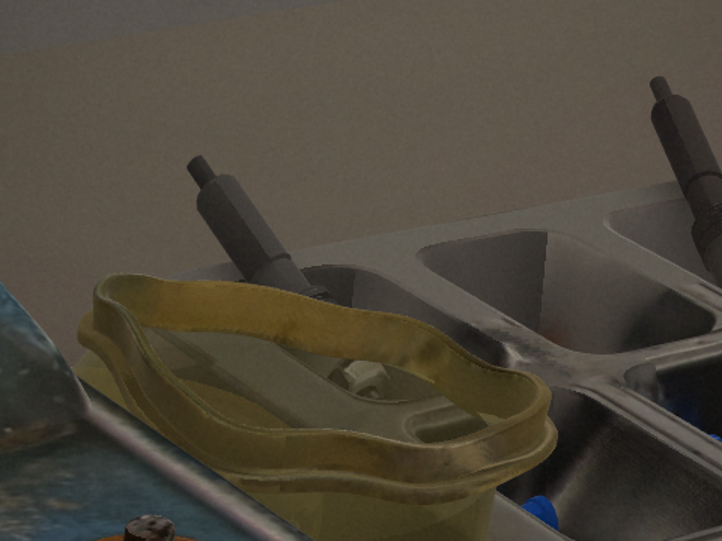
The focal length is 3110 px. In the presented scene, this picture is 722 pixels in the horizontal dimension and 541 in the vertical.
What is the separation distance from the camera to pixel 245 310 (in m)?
0.836

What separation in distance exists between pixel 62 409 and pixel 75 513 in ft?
0.155

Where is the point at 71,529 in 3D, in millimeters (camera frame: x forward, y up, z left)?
(634, -53, 59)

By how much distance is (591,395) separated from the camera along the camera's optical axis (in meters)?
0.924

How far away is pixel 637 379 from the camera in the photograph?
0.949m

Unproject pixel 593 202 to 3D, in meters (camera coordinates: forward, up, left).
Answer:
(1.079, 0.024, -0.081)

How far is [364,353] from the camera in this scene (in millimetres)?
840

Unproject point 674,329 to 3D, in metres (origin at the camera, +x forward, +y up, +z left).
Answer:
(1.004, -0.019, -0.101)

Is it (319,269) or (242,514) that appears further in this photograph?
(319,269)

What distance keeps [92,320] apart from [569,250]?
0.979 feet

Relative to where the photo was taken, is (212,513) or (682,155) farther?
(682,155)

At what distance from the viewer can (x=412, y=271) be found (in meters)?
1.006

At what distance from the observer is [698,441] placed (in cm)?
90.0

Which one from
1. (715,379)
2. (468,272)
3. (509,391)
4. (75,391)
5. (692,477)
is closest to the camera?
(75,391)

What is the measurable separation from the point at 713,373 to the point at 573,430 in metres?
0.065

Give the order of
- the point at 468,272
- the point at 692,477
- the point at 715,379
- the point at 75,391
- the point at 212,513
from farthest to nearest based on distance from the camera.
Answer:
the point at 468,272, the point at 715,379, the point at 692,477, the point at 75,391, the point at 212,513

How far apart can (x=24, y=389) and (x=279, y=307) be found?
164 mm

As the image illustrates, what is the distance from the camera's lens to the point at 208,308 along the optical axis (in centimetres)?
83.1

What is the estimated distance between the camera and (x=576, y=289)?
1.041m

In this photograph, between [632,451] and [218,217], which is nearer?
[632,451]

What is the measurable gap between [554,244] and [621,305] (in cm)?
3.8

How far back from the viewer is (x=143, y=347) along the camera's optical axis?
2.434 feet

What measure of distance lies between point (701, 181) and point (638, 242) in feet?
0.100
